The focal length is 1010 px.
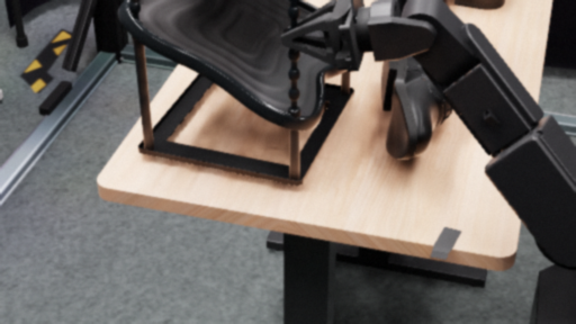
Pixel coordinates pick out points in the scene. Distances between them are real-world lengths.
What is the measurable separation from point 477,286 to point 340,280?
307 mm

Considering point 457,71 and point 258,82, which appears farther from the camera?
point 258,82

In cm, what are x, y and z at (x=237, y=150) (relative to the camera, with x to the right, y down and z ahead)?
(-7.5, -1.8, 151.8)

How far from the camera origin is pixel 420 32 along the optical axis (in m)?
1.221

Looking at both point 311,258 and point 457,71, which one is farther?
point 311,258

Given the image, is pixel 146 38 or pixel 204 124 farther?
pixel 204 124

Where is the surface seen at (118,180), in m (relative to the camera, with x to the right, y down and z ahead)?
(-0.244, 0.027, 1.457)

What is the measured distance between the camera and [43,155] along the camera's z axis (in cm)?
269.4

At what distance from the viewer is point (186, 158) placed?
1.466 m

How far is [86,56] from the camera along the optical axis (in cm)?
311.9

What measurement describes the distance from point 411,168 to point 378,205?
10.3 cm

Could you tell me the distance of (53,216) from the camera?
8.156ft

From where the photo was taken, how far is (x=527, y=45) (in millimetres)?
1776

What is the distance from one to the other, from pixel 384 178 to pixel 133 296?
97.1 centimetres

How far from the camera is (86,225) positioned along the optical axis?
2.458 metres

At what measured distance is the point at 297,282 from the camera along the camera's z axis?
154.5 centimetres

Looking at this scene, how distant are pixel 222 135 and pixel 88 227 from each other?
0.999m
